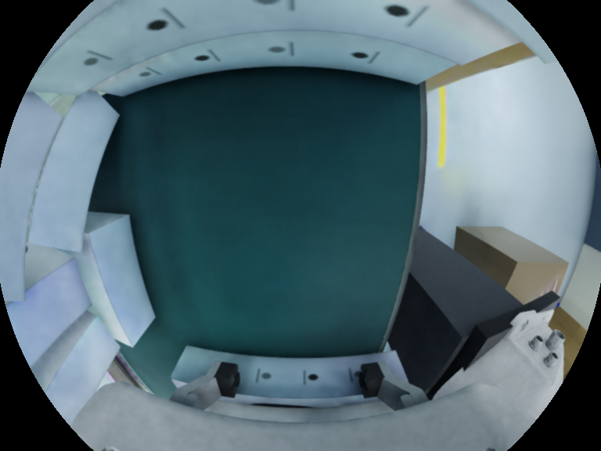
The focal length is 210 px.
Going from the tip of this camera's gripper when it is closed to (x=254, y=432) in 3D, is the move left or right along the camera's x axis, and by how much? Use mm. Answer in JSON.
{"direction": "left", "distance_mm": 17}

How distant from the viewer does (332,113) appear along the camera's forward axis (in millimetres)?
84

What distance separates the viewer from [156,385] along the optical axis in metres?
0.164

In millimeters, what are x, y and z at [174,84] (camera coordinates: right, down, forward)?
(-64, -72, 76)

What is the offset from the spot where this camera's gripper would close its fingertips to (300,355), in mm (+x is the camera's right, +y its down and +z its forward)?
(0, 0, 21)

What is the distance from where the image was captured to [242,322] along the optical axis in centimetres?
11.9

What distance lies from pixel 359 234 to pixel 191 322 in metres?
0.123

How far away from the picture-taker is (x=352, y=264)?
4.19 inches

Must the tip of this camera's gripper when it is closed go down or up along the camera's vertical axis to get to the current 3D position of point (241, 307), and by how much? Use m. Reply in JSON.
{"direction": "up", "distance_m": 0.043}

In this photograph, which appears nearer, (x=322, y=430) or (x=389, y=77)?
(x=322, y=430)

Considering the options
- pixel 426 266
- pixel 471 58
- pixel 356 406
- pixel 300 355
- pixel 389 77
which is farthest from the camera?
pixel 426 266

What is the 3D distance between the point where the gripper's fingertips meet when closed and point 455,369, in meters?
0.174

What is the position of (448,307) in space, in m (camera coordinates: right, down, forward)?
(0.165, 0.091, 0.182)

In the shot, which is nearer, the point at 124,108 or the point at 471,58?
the point at 471,58

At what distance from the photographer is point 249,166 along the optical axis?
0.299 feet

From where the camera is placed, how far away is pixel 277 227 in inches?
3.94

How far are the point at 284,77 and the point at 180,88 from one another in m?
0.053

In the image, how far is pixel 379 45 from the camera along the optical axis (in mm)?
50

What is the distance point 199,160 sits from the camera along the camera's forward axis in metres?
0.090

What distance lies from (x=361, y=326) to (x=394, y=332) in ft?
0.739

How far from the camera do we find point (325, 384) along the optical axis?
0.352 ft

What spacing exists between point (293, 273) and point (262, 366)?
76 mm

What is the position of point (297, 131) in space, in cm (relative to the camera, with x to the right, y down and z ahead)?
(-0.1, -4.1, 8.6)

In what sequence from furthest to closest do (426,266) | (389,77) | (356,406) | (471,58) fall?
1. (426,266)
2. (356,406)
3. (389,77)
4. (471,58)

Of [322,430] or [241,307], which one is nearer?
[322,430]

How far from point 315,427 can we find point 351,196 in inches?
4.02

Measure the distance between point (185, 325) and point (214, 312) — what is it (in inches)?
1.27
